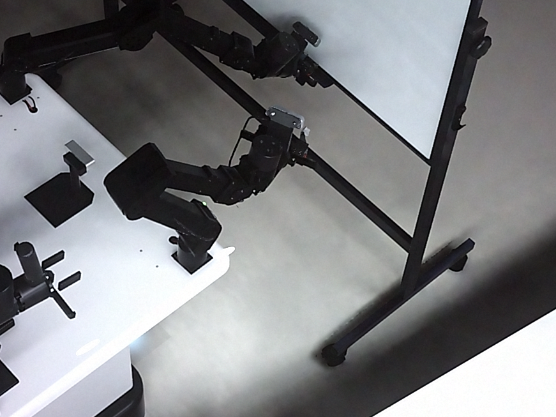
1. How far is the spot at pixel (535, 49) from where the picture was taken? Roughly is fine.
394 centimetres
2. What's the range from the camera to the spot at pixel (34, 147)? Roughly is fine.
270 centimetres
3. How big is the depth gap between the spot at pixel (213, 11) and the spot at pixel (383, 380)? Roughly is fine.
72 centimetres
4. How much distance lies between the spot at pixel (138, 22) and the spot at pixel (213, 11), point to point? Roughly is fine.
136 centimetres
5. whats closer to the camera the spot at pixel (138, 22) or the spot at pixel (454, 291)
The spot at pixel (138, 22)
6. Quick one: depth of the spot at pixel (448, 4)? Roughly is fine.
244 centimetres
